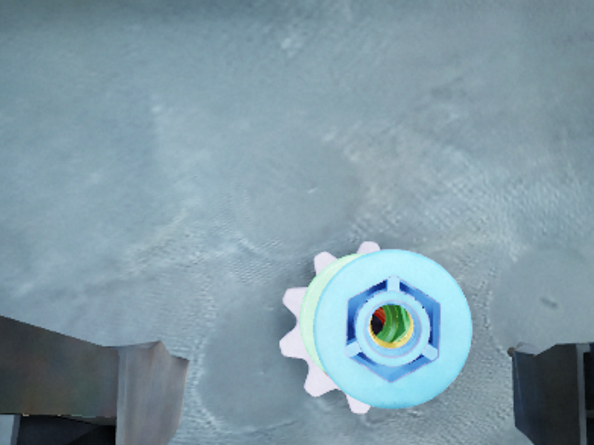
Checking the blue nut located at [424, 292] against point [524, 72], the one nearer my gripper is the blue nut located at [424, 292].
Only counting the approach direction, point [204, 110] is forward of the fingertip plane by ten centimetres.
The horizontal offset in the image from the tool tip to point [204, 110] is five centimetres left.
